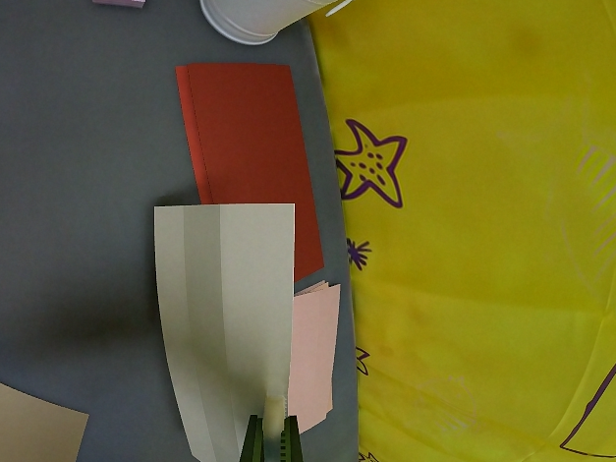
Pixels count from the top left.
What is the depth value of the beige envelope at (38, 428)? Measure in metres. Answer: 0.113 metres.
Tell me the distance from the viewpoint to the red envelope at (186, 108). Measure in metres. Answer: 0.193 metres.
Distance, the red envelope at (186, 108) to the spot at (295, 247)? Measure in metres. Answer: 0.165 metres.
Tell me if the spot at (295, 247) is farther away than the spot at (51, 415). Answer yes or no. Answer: Yes.
